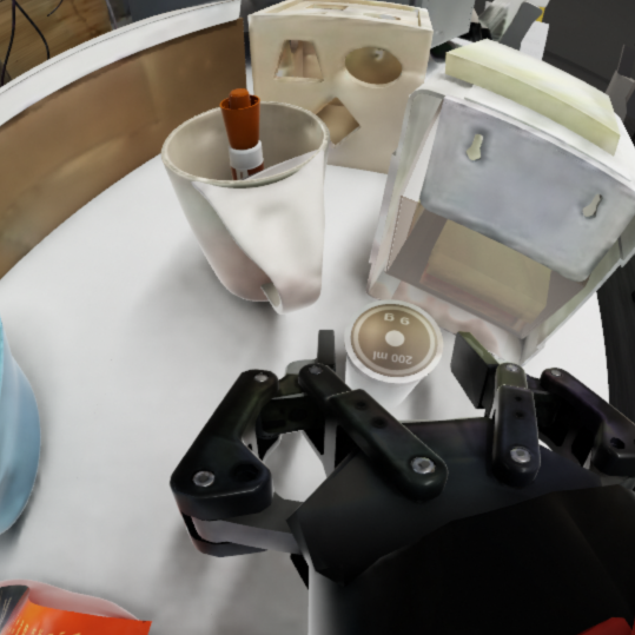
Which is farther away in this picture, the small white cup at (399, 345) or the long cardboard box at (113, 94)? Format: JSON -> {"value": "long cardboard box"}
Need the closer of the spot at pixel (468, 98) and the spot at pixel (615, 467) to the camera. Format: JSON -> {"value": "spot at pixel (615, 467)"}
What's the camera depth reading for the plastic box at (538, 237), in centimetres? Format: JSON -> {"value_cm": 12.5}
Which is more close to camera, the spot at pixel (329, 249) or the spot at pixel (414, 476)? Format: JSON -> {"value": "spot at pixel (414, 476)"}
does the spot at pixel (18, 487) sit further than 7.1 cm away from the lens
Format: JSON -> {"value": true}
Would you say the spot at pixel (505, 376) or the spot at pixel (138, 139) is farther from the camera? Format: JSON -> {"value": "spot at pixel (138, 139)"}
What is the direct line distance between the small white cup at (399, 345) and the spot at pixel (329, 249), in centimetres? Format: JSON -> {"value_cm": 11.6}
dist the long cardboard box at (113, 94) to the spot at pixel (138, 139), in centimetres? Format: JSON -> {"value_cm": 5.9}
